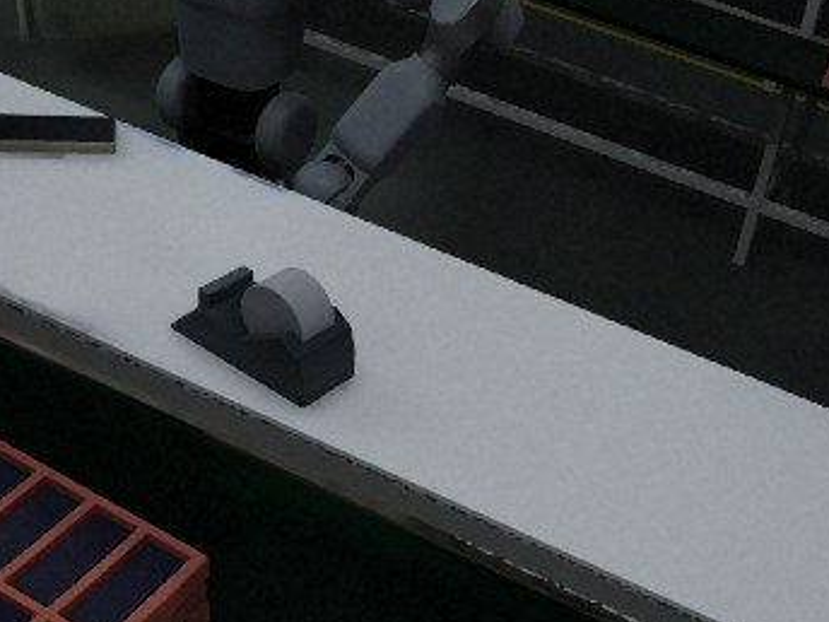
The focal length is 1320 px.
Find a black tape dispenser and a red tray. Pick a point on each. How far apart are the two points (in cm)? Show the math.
Black tape dispenser: pixel (256, 326), depth ≈ 134.8 cm
Red tray: pixel (3, 550), depth ≈ 144.3 cm
Gap across the image ≈ 38.3 cm
Depth gap = 144.3 - 134.8 = 9.5 cm
Total distance = sqrt(gap across the image^2 + depth gap^2) = sqrt(38.3^2 + 9.5^2) = 39.5 cm
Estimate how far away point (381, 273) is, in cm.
155.4
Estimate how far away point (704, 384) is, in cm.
149.1
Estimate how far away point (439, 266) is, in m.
1.586
